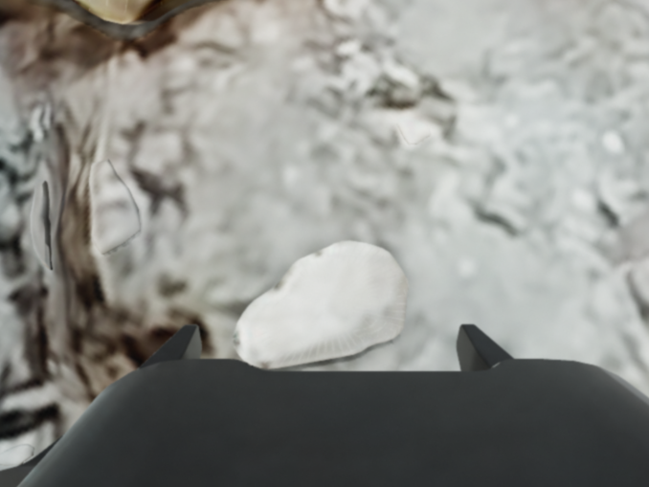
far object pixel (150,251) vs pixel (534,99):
pixel (534,99)
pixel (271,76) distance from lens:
224 millimetres
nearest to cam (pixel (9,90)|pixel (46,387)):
pixel (46,387)
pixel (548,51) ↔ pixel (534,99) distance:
34 millimetres
